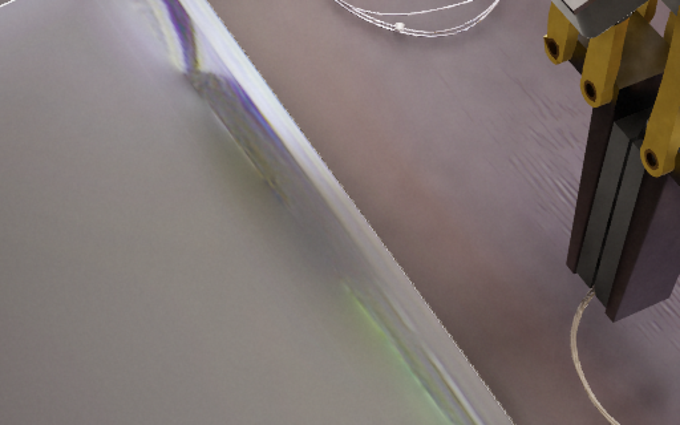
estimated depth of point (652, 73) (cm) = 50.2
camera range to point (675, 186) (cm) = 49.8
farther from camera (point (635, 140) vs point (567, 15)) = point (635, 140)
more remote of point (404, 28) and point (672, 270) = point (404, 28)
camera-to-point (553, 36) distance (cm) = 51.0
